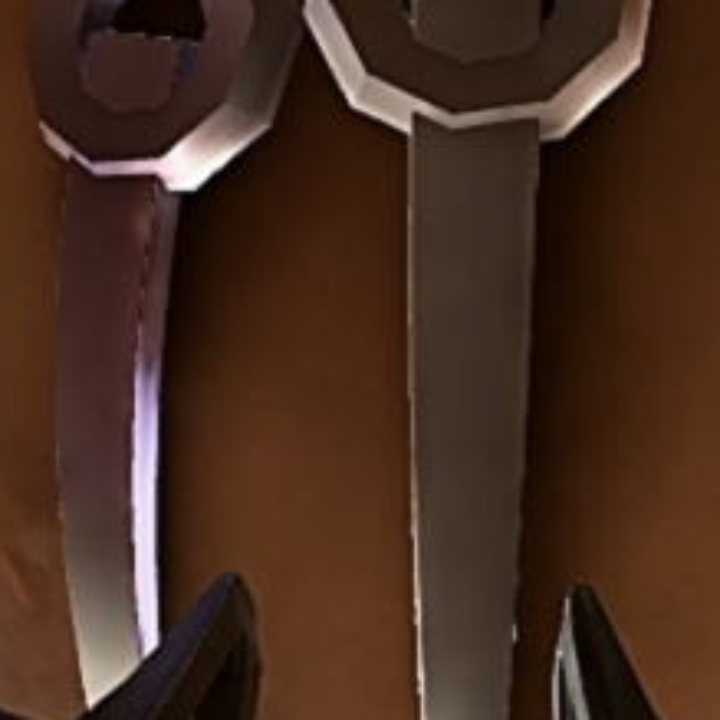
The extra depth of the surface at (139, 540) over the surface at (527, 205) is 5.0 centimeters.
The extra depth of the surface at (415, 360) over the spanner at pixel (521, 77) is 2.3 centimeters.
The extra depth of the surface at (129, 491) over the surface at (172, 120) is 3.5 centimeters.
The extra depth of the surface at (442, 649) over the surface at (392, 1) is 4.6 centimeters.
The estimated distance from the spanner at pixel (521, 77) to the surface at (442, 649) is 13.8 centimeters.
